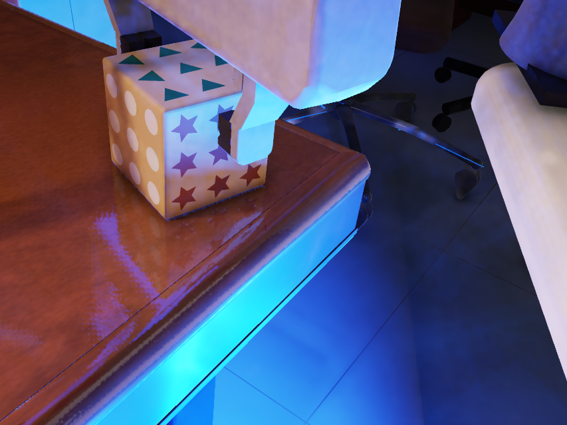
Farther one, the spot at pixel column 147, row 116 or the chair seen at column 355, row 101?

The chair seen at column 355, row 101.

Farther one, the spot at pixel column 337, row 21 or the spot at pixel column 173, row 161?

The spot at pixel column 173, row 161.

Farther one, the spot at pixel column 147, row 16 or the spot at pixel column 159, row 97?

The spot at pixel column 147, row 16.

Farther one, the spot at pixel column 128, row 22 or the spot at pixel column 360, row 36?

The spot at pixel column 128, row 22.

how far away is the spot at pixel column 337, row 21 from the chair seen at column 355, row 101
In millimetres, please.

About 1528 millimetres.

